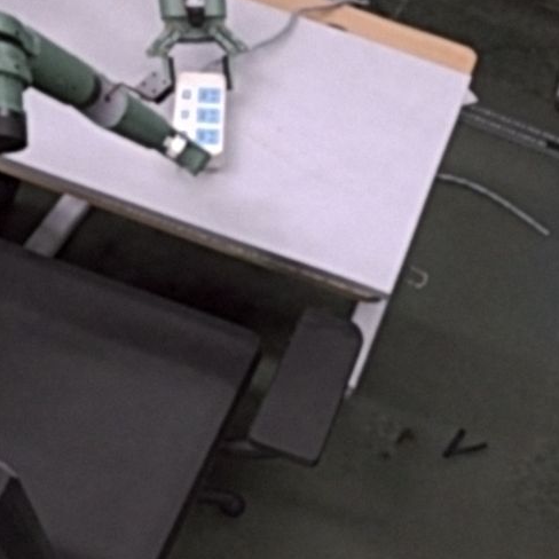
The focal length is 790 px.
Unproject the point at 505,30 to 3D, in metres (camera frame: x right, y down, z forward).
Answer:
(0.723, -0.794, 2.491)

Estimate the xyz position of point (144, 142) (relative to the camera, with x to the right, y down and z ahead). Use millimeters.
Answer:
(-138, -142, 852)

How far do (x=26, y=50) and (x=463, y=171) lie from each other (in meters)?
1.578

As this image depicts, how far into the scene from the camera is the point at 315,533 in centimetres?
149.6

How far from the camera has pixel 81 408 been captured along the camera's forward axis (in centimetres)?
113.8

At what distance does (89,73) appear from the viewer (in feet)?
2.537

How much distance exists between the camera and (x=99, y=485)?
1.074 meters

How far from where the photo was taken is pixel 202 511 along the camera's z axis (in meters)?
1.508

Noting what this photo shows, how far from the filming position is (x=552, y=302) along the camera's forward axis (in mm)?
1864

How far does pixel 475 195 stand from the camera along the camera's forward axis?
2.054 metres

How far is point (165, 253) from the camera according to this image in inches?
73.24

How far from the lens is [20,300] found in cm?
123.5

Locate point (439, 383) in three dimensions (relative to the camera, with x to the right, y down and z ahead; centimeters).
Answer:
(35.3, 22.8, 170.9)
